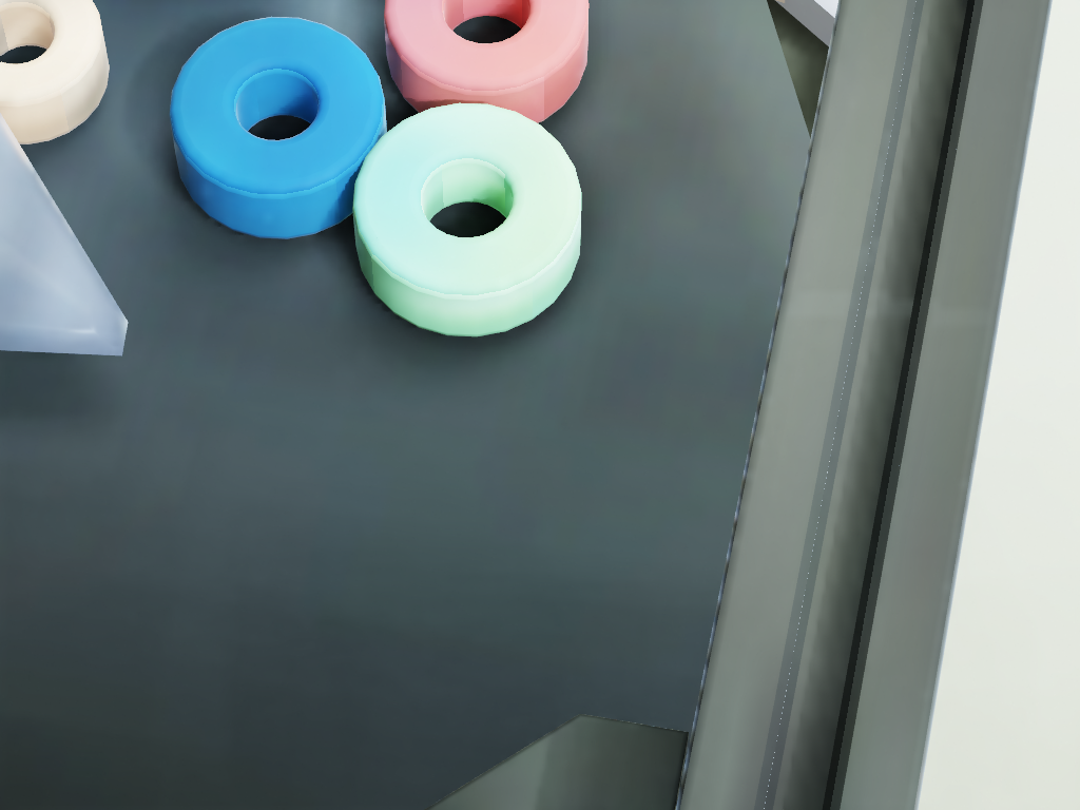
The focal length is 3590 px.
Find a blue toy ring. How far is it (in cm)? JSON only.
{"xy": [336, 97], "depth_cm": 59.9}
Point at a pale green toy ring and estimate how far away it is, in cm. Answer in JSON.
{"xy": [391, 209], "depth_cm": 58.9}
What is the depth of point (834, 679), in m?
0.314
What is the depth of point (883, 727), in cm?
30.5
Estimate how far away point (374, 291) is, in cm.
59.6
